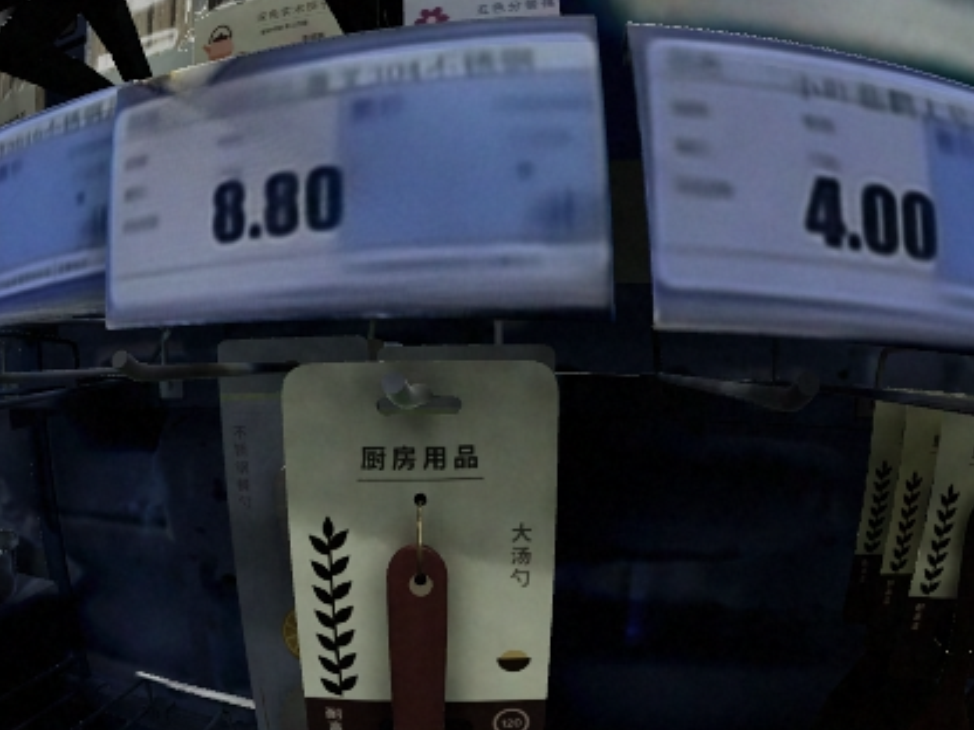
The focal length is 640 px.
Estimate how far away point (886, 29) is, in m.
0.088
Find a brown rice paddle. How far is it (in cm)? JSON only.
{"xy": [970, 625], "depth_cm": 22.5}
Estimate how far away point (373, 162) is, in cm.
8.4
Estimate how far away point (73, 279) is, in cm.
10.2
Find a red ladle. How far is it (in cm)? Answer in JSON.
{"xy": [385, 562], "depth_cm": 16.8}
